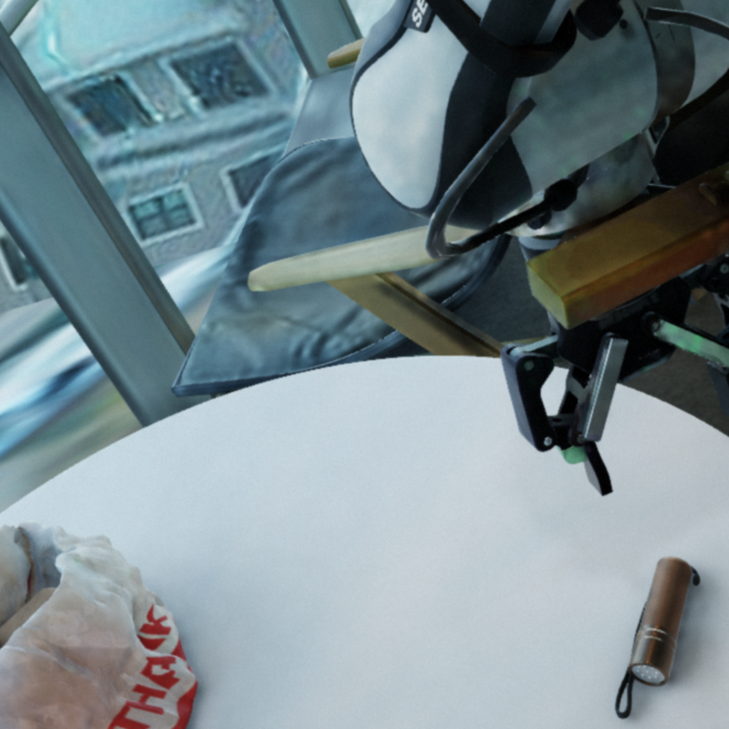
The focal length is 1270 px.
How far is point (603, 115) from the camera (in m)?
0.537
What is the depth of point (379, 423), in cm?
117.4
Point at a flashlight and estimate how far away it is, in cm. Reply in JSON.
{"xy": [668, 578], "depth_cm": 87.5}
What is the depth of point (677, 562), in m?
0.884
